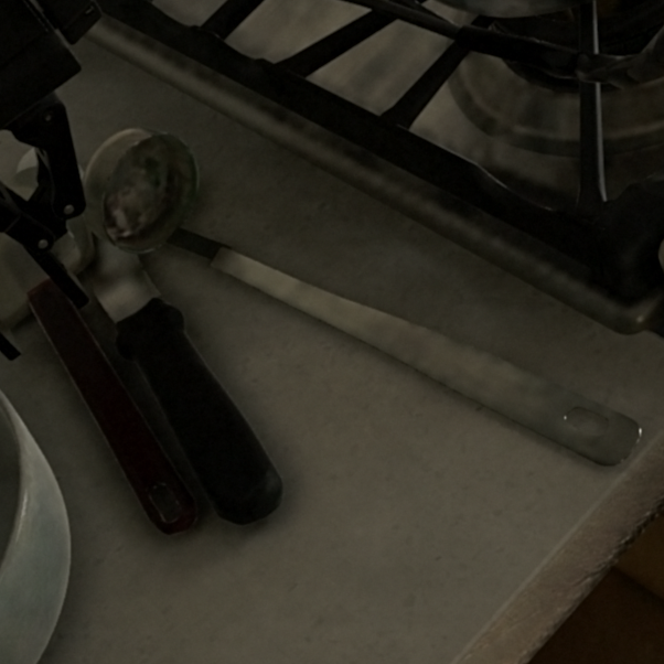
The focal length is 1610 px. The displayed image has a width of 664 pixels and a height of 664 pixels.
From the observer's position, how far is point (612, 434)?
59.4 centimetres

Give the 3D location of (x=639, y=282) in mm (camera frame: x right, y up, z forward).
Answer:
(115, 18, 609)

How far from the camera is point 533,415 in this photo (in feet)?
2.007

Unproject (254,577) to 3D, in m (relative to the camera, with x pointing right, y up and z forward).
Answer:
(-0.030, -0.094, 0.617)

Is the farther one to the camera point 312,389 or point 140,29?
point 140,29

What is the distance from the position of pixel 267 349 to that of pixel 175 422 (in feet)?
0.177

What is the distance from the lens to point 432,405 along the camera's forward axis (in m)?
0.635

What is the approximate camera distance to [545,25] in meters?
0.727

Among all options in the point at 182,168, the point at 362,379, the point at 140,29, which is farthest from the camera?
the point at 140,29

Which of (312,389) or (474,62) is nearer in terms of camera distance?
(312,389)

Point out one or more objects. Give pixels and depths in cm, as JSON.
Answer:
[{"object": "steel ladle", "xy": [134, 184], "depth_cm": 74.3}]

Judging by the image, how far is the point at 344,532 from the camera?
614mm

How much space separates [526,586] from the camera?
1.880 feet

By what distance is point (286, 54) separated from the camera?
853 millimetres

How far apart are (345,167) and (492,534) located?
204mm

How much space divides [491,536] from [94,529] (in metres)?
0.172

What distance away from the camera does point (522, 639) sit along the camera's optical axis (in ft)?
1.926

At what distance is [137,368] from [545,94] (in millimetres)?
225
